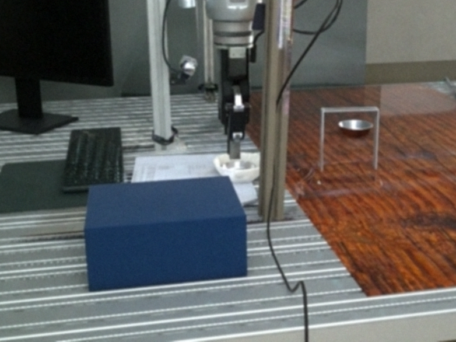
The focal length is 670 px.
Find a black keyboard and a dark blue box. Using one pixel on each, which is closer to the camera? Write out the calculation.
Black keyboard: at (101, 159), depth ~ 127.6 cm
Dark blue box: at (144, 230), depth ~ 82.4 cm
Compare the depths: 82.4 < 127.6
Closer to the camera: dark blue box
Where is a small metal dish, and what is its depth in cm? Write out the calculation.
Location: (357, 128)
Edges: (340, 128), (370, 128)
Span in the image = 370 - 340 = 30 px
Physical span ~ 6.4 cm
Depth = focal length * physical span / span in the image = 670 * 6.4 / 30 = 142.9 cm
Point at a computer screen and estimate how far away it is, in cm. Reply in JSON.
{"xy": [37, 5], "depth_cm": 149.4}
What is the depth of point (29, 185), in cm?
119.2
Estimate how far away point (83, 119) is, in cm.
163.3
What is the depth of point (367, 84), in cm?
218.5
